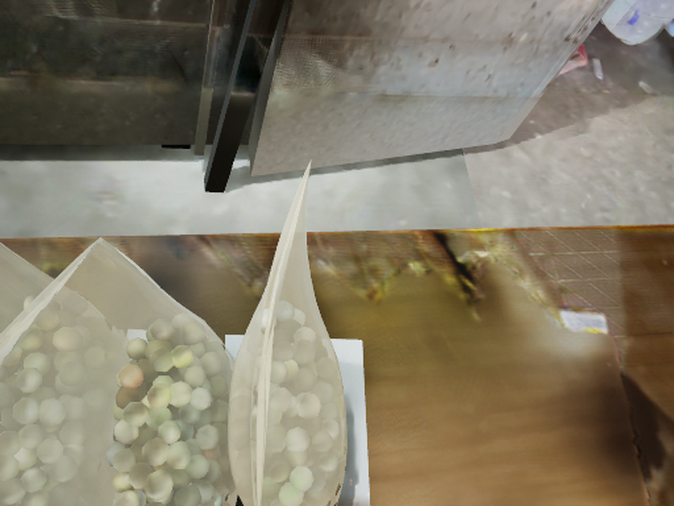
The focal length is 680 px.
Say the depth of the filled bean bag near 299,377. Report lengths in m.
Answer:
0.166
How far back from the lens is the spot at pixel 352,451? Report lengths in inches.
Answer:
10.1
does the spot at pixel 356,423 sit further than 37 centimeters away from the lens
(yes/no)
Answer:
No.
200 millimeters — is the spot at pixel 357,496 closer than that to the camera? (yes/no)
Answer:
No.
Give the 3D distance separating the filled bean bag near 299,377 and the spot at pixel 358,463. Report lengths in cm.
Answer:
10.2
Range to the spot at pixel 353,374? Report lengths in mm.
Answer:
269
